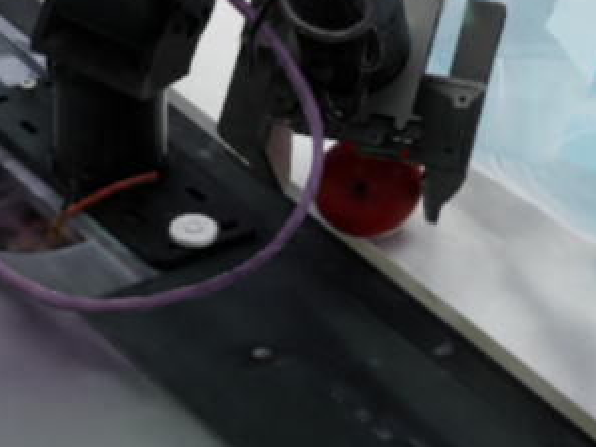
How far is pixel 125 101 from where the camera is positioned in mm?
1330

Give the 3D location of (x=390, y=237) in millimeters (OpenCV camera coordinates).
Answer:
(51, 8, 1353)

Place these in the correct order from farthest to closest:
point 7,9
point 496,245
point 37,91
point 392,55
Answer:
point 7,9, point 37,91, point 496,245, point 392,55

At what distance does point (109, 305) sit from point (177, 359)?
48mm

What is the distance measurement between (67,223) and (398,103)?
8.14 inches

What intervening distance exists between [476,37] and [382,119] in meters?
0.074

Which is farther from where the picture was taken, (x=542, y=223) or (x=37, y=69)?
(x=37, y=69)

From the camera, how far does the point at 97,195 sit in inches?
52.74

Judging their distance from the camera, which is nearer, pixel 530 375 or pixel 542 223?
pixel 530 375

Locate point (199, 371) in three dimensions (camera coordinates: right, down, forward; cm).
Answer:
(-5.0, 7.5, 123.7)

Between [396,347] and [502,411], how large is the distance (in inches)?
2.53

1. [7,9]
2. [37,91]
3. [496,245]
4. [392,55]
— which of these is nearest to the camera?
[392,55]

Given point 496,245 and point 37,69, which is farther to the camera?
point 37,69

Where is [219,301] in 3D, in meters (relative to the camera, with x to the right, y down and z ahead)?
(-0.041, 0.041, 1.289)

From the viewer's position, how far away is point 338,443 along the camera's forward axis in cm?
119.4

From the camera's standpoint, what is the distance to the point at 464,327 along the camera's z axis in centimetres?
129.7

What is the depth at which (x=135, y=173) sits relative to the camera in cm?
135.8

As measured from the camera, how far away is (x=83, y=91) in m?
1.335

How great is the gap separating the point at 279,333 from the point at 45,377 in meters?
0.126

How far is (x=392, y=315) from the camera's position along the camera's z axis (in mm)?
1313

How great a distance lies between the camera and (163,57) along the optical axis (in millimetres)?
1317

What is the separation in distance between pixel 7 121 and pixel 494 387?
0.341 metres

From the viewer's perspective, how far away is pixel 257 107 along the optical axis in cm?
129.1
